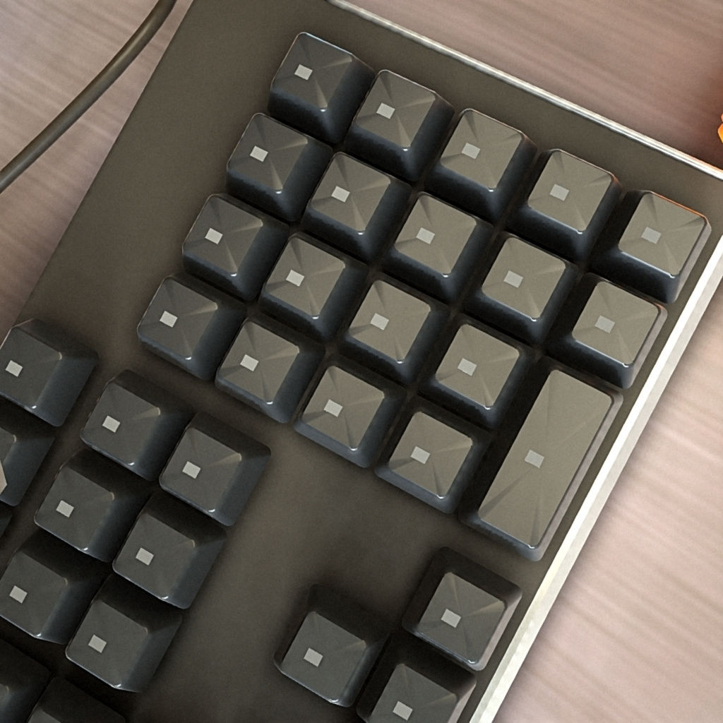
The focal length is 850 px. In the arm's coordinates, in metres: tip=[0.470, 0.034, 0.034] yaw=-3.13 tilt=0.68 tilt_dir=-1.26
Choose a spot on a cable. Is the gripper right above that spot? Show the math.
Cable: at (23, 162)
Spot straight below the gripper: (509, 456)
Gap right in the picture ≈ -0.108 m
Gap up in the picture ≈ 0.074 m
Picture right, in the arm's axes = (cos(yaw), sin(yaw)) = (cos(-3.13), sin(-3.13)) = (-1.000, -0.012)
Picture up, in the arm's axes = (-sin(yaw), cos(yaw)) = (0.012, -1.000)
Move = gap right * picture right + gap up * picture up = -0.108 * (-1.000, -0.012) + 0.074 * (0.012, -1.000) = (0.109, -0.073) m
Target = tip + move = (0.470, 0.034) + (0.109, -0.073) = (0.579, -0.039) m
Distance to move = sqrt(0.109^2 + (-0.073)^2) = 0.131 m
Lined up (within 0.02 m)? 0.131 >= 0.02, so no
